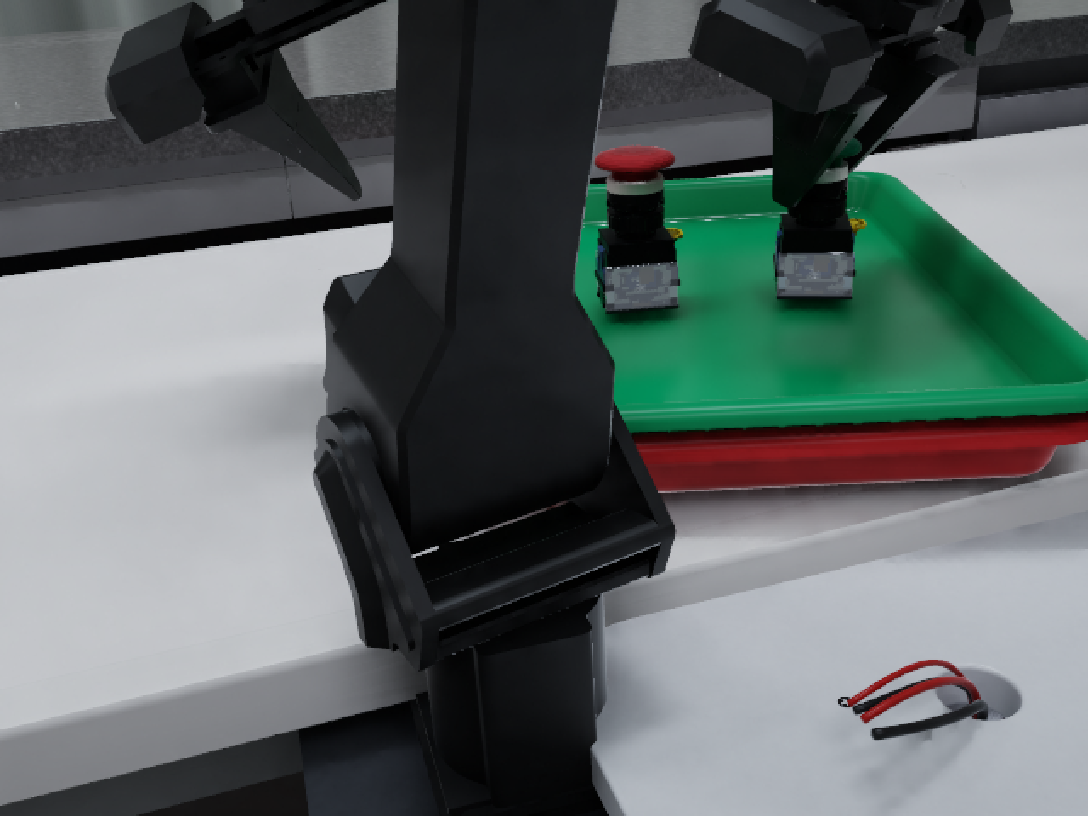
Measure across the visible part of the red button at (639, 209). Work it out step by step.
Real span ≈ 7.8 cm
Edges: (639, 146), (639, 311)
Apparent span = 311 - 146 = 165 px
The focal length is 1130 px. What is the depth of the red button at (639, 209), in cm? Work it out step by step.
Distance = focal length * real span / apparent span = 1130 * 7.8 / 165 = 53.4 cm
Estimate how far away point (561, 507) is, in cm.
37.1
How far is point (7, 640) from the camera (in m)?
0.381
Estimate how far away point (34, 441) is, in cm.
52.3
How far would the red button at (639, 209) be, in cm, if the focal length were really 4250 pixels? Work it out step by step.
Distance = focal length * real span / apparent span = 4250 * 7.8 / 165 = 200.9 cm
